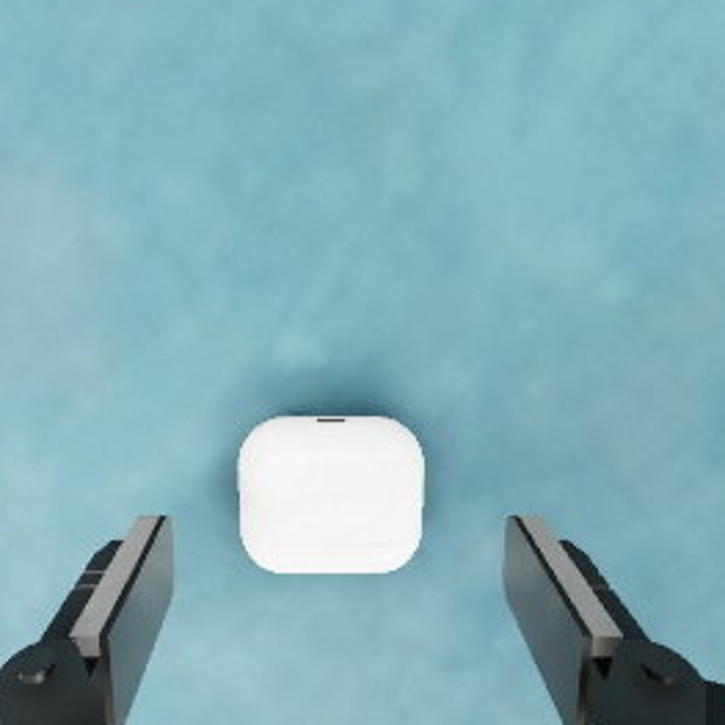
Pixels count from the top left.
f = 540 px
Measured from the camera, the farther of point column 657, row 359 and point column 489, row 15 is point column 657, row 359.
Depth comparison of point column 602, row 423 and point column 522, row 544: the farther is point column 602, row 423.
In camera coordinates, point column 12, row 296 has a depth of 5.8 in.
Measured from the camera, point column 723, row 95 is 5.8 in away.
